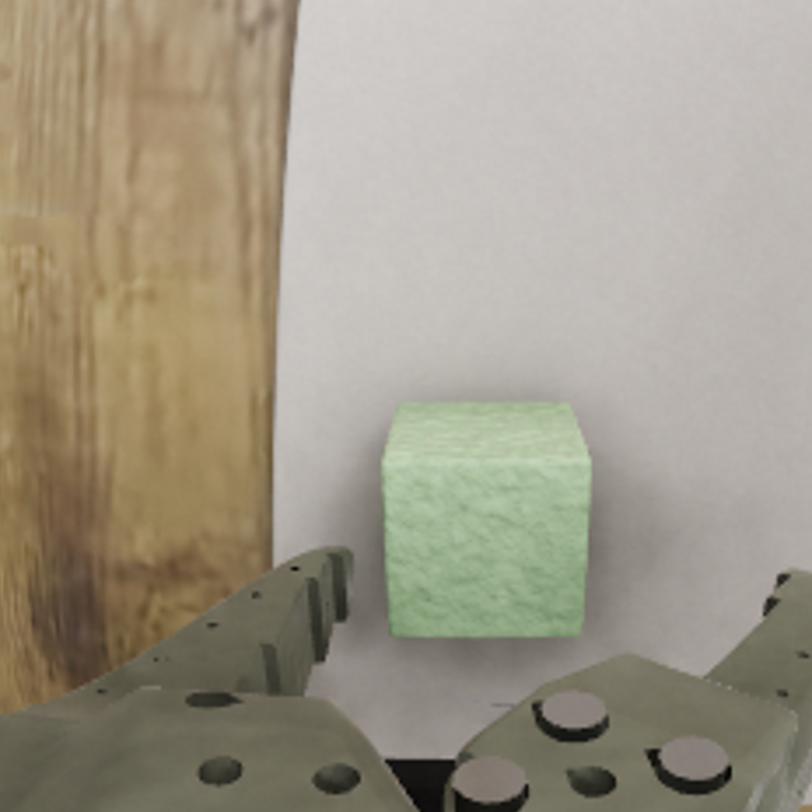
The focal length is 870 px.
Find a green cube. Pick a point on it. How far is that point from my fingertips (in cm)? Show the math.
Where the fingertips would meet: at (452, 559), depth ≈ 13.9 cm
Green cube: at (463, 561), depth ≈ 14.2 cm
Forward = object depth - fingertip depth = 14.2 - 13.9 = 0.3 cm
Right of the fingertips ≈ 0.2 cm
Down from the fingertips ≈ 0.1 cm
Total distance = sqrt(forward^2 + right^2 + down^2) = sqrt(0.3^2 + 0.2^2 + 0.1^2) = 0.4 cm
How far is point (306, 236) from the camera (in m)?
0.159
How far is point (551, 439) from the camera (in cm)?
14.7
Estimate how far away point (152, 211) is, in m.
0.169
